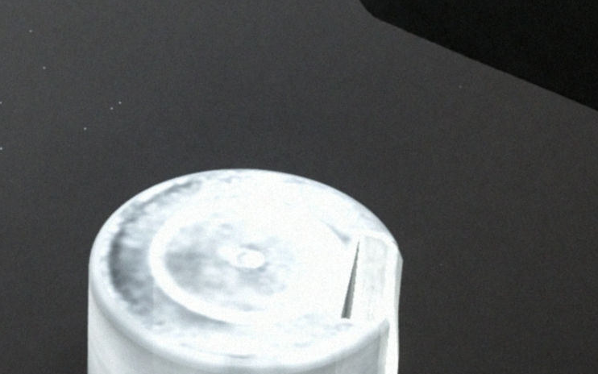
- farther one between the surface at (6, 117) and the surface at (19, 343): the surface at (6, 117)
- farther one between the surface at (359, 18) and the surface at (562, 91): the surface at (359, 18)
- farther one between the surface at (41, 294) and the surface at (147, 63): the surface at (147, 63)
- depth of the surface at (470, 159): 45.0 centimetres
